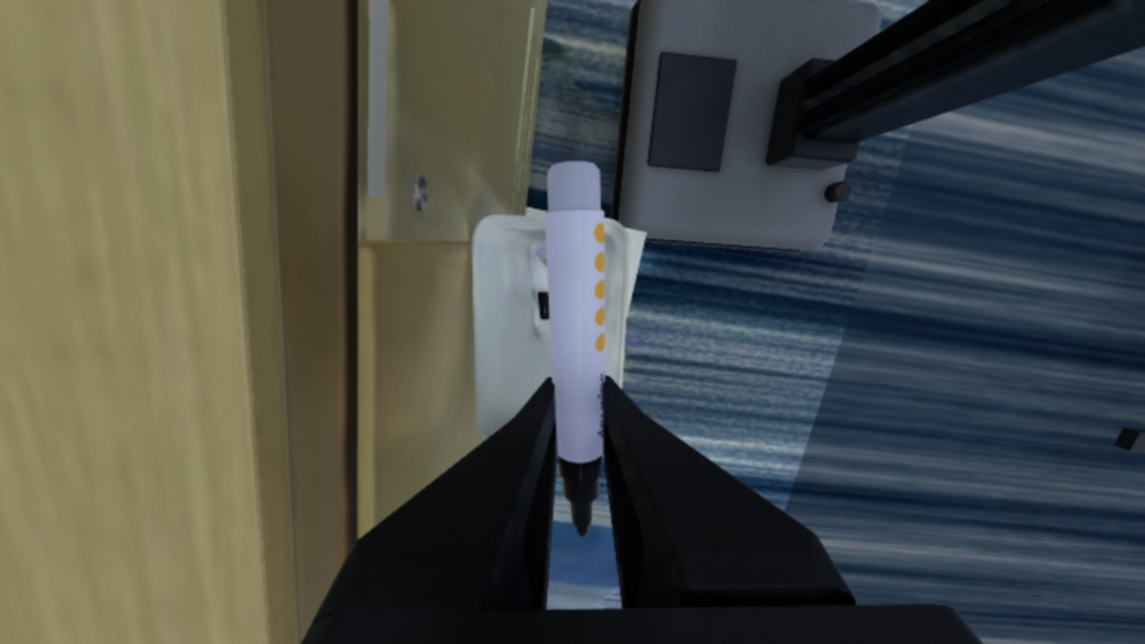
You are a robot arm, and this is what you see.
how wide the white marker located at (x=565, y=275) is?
around 0.016 metres
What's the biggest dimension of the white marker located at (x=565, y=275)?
around 0.119 metres
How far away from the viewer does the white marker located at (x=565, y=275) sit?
around 0.092 metres
